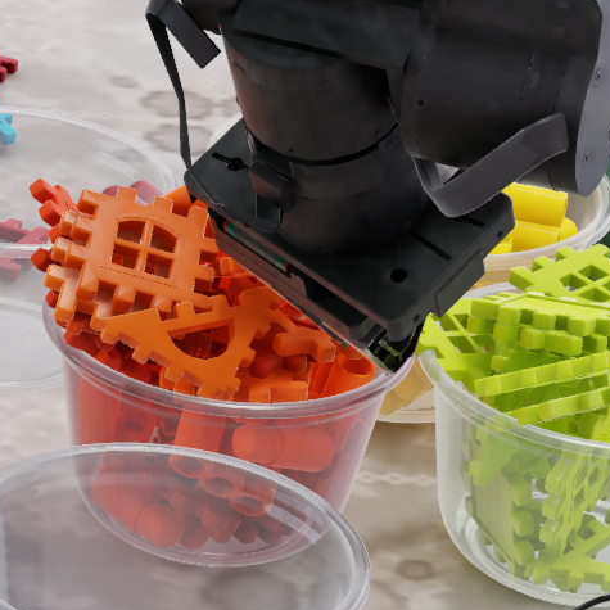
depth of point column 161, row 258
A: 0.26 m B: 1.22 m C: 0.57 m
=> B
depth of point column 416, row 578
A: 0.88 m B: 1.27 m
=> B
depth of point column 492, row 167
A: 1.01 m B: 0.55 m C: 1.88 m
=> A
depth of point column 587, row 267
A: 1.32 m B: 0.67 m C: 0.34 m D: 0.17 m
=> A
